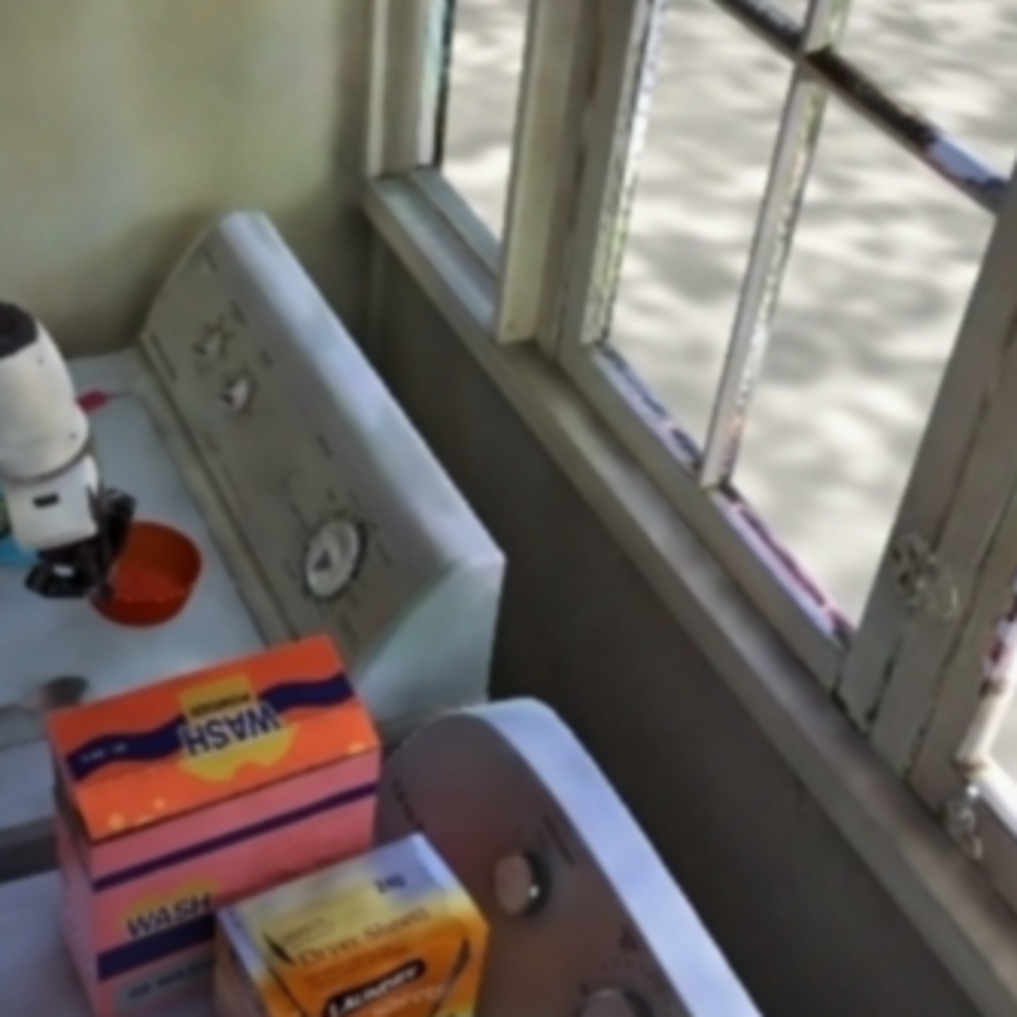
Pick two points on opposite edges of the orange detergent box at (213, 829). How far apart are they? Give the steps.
Physical size ≈ 24.5 cm
Edges: (60, 876), (376, 781)
Size in pixels = √((376 - 60)² + (876 - 781)²) = 330 px
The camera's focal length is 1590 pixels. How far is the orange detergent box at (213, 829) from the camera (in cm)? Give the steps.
Depth = focal length · physical size / size in pixels = 1590 · 24.5 / 330 = 118.0 cm
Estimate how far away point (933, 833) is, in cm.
124.7
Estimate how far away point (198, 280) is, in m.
1.858
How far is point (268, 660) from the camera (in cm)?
120.8
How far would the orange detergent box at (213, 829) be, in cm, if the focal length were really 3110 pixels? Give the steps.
Depth = focal length · physical size / size in pixels = 3110 · 24.5 / 330 = 230.9 cm
